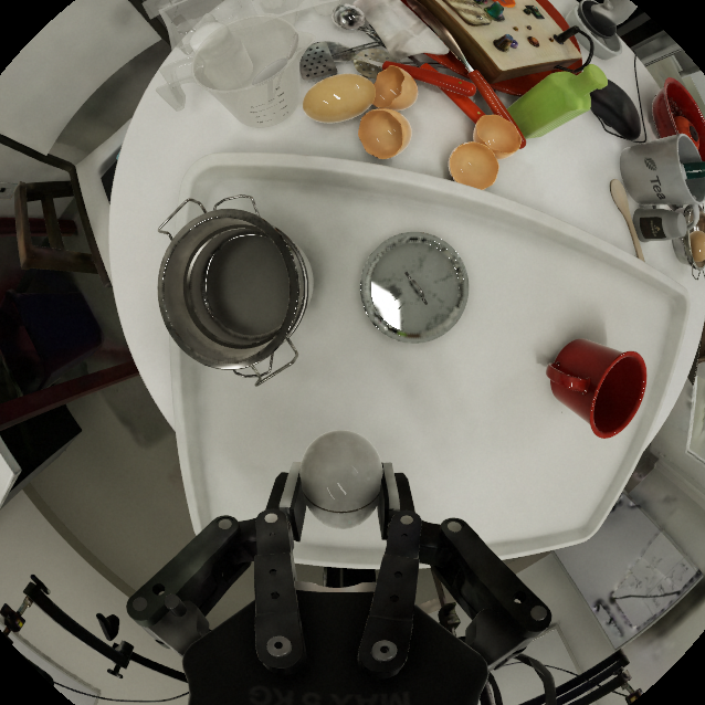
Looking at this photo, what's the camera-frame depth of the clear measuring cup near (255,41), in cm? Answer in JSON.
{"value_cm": 15.2}
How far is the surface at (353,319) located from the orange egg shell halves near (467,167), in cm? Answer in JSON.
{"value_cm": 18.3}
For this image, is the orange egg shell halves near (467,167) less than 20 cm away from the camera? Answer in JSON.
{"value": false}
